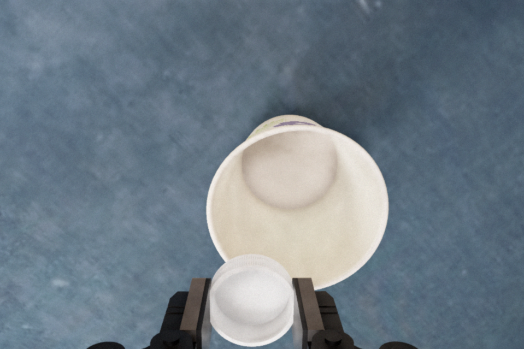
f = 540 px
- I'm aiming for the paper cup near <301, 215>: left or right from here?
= right
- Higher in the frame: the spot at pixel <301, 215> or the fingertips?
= the spot at pixel <301, 215>
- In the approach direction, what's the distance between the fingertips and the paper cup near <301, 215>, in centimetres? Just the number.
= 10.4
